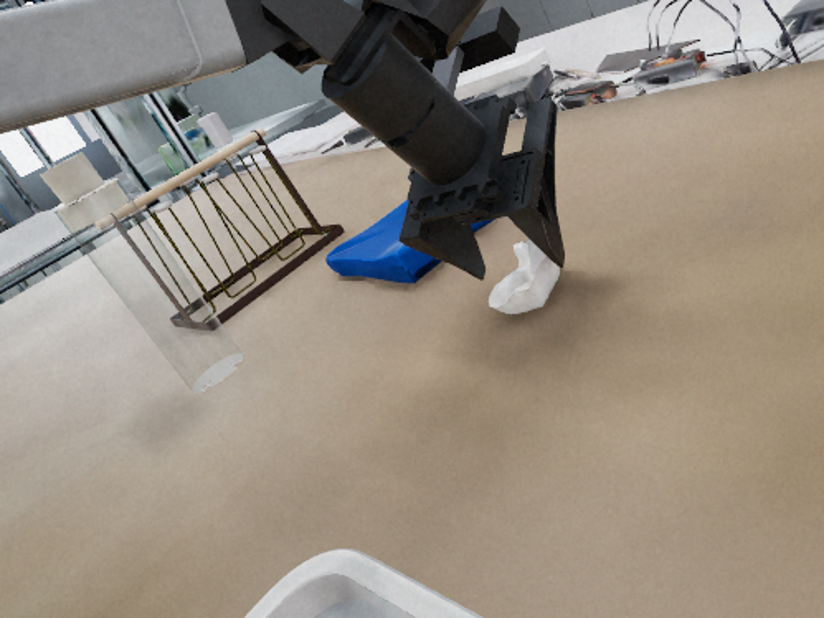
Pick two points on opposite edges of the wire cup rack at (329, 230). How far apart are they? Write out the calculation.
Real size: about 18.7 cm
Edge pixels: (198, 163), (283, 277)
Size in the image = sqrt((283 - 198)^2 + (277 - 163)^2) = 142 px
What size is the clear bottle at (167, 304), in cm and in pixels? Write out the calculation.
Real size: about 21.4 cm
Edge pixels: (87, 198), (225, 381)
Size in the image = sqrt((225 - 87)^2 + (381 - 198)^2) = 229 px
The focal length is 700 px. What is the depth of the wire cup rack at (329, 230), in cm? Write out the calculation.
Distance from the camera = focal length * real size / size in the image = 700 * 18.7 / 142 = 92.2 cm
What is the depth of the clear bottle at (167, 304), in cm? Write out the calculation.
Distance from the camera = focal length * real size / size in the image = 700 * 21.4 / 229 = 65.4 cm
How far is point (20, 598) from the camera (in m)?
0.506
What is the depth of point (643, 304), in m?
0.493
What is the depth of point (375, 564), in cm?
20.7
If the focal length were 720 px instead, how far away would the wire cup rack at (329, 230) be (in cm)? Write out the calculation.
Distance from the camera = focal length * real size / size in the image = 720 * 18.7 / 142 = 94.8 cm
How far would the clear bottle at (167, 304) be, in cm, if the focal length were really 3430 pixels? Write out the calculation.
Distance from the camera = focal length * real size / size in the image = 3430 * 21.4 / 229 = 320.5 cm
